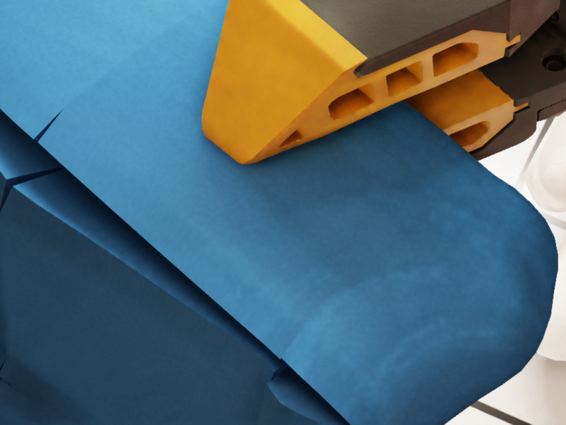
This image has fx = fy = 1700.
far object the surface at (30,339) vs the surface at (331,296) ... The surface at (30,339).
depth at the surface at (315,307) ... 34.2 cm.
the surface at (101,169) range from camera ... 36.0 cm.
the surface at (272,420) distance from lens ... 34.7 cm.
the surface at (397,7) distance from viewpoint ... 33.9 cm.
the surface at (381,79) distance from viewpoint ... 34.5 cm.
